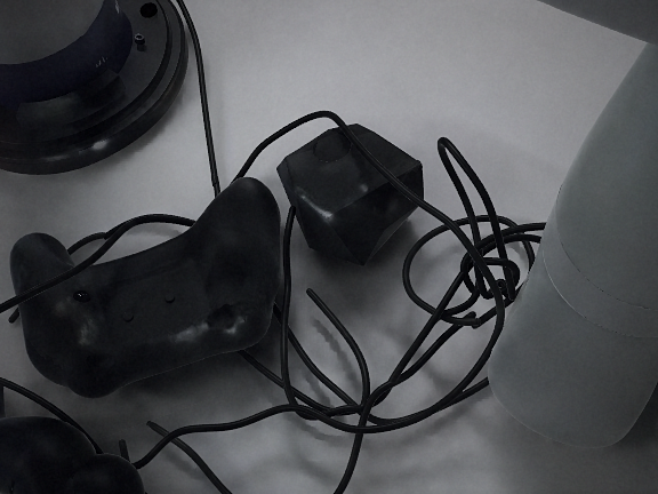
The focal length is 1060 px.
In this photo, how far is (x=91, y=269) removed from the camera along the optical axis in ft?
1.812

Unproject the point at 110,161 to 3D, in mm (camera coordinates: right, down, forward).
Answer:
(-133, -52, 641)

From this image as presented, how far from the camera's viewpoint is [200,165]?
630 mm

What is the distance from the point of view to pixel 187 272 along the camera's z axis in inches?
21.27

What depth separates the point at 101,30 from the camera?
620 millimetres

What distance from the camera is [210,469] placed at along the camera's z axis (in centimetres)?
53.3

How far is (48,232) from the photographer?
2.041ft

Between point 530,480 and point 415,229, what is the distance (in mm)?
152

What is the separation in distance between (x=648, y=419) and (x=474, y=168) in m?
0.169

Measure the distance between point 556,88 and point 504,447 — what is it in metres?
0.219

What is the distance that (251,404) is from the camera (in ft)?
1.810

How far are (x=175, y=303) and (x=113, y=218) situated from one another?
0.362 feet

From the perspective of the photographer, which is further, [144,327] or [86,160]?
[86,160]

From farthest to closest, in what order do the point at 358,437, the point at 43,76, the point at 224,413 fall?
the point at 43,76, the point at 224,413, the point at 358,437

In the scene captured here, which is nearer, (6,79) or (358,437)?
(358,437)

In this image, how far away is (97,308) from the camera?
1.766 feet

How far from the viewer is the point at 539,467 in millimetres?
515

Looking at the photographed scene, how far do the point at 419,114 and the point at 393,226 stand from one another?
9.7 centimetres

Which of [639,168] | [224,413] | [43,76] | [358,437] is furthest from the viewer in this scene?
[43,76]

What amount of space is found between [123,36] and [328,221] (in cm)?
20.3

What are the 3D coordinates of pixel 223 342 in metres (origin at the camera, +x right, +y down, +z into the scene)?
(-0.053, 0.048, 0.529)

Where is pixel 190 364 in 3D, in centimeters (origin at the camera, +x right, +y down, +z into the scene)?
(-7.5, 6.3, 56.8)
